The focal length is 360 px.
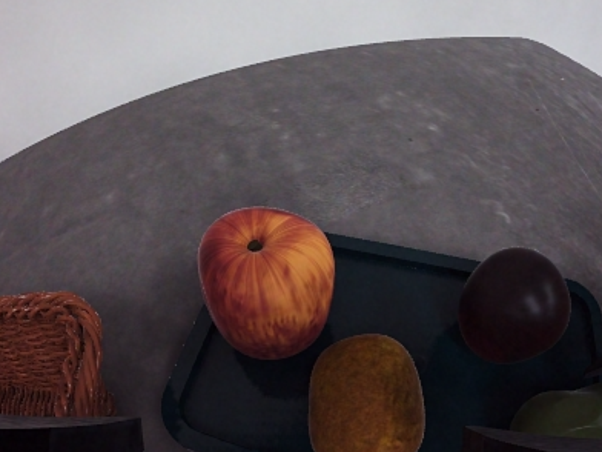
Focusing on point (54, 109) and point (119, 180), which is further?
point (54, 109)

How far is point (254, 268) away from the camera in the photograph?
0.497 feet

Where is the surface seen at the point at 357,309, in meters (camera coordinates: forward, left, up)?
(0.217, -0.034, -0.052)

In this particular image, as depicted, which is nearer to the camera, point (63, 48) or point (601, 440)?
point (601, 440)

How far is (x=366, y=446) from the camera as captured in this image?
0.123 m

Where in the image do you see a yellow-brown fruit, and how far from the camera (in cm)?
(352, 383), 14.3 cm

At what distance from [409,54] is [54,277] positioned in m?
0.558

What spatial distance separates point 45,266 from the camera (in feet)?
0.864

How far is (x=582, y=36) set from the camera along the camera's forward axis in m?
0.724

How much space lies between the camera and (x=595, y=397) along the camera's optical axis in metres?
0.109

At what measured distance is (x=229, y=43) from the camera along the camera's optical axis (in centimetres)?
47.9

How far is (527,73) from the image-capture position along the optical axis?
1.610 feet

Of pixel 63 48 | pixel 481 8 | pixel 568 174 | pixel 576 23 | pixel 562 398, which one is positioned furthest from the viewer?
pixel 576 23

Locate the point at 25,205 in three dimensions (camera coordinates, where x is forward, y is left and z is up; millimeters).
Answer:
(328, 314, 29)

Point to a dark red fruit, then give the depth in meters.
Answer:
(527, 308), 0.141 meters

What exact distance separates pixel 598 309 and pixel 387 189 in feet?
0.635

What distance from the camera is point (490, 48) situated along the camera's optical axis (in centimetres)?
56.8

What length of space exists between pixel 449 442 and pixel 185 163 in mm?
318

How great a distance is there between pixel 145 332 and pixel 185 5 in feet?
1.378
